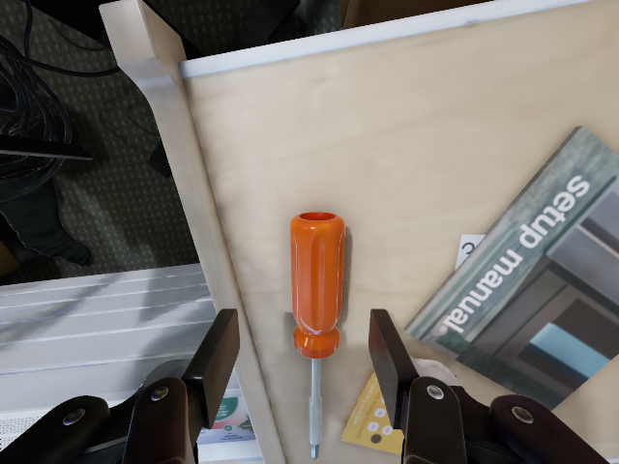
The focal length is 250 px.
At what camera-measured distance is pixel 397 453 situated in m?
0.20

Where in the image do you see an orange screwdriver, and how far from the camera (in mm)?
(318, 319), 139 mm

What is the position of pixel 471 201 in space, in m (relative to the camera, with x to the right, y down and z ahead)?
(0.097, -0.018, 0.149)

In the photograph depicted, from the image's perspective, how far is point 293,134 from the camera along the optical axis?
138mm

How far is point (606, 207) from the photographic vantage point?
14.6cm

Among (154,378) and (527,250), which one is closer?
(154,378)

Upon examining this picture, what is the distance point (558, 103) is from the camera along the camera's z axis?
0.441ft

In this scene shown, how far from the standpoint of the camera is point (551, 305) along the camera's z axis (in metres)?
0.17

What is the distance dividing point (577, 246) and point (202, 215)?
0.753ft

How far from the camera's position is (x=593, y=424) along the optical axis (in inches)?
7.94

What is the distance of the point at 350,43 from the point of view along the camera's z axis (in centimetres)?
12.6

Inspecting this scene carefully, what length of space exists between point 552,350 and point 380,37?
23.2cm

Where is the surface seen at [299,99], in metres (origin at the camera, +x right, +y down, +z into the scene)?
(-0.005, -0.071, 0.133)

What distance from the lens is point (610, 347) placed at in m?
0.17

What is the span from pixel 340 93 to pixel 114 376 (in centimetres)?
45.8

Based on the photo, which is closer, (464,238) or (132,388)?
(464,238)

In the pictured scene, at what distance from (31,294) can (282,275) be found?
35.21 inches

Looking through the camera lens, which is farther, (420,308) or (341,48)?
(420,308)
